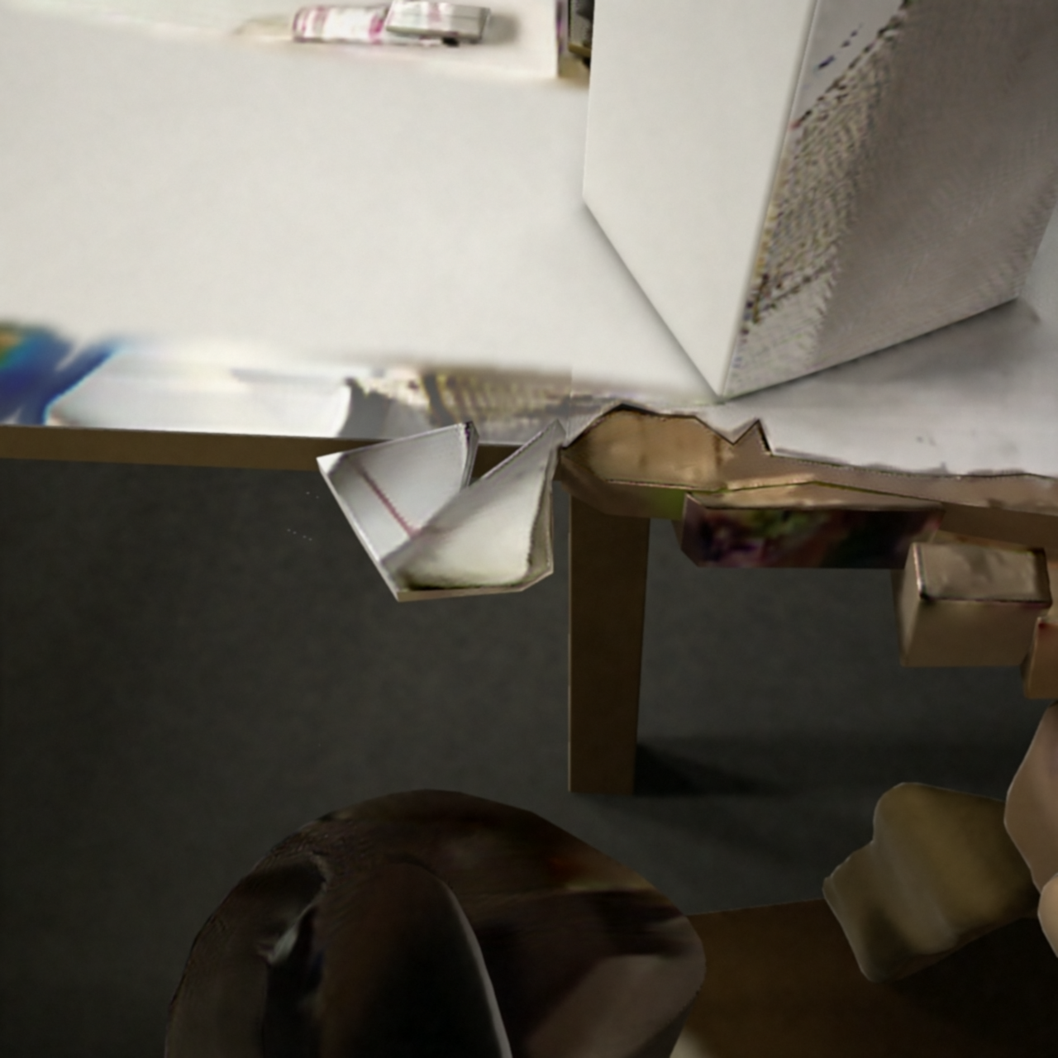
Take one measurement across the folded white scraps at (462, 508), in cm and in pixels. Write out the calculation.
True size: about 6.6 cm
Edges: (348, 519), (552, 501)
Size in the image = sqrt((552 - 348)^2 + (519 - 501)^2) = 205 px
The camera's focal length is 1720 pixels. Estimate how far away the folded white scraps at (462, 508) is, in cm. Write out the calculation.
Depth = focal length * true size / size in the image = 1720 * 6.6 / 205 = 55.4 cm
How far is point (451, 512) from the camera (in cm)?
55.0
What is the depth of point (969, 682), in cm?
138.8
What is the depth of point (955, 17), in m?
0.48
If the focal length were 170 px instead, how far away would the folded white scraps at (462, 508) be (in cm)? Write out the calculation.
Depth = focal length * true size / size in the image = 170 * 6.6 / 205 = 5.5 cm
